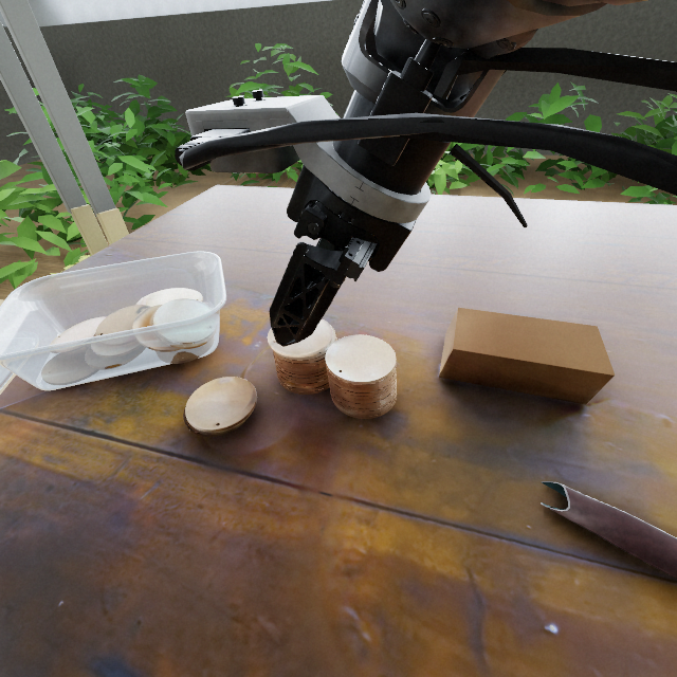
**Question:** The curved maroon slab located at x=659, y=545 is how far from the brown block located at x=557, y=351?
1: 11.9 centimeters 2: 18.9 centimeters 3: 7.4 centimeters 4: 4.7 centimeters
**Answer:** 1

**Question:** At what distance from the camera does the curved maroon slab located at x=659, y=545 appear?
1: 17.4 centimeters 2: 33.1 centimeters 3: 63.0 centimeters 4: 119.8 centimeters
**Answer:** 1

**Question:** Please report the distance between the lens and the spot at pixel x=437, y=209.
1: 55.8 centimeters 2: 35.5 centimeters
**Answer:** 1

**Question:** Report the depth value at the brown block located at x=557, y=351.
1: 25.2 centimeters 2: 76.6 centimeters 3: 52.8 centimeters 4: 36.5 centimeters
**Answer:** 1

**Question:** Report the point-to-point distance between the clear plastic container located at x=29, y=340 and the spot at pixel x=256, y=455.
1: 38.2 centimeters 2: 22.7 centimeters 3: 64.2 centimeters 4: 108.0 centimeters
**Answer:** 2

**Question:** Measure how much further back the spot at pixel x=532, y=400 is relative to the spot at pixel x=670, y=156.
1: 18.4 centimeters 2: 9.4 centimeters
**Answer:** 1

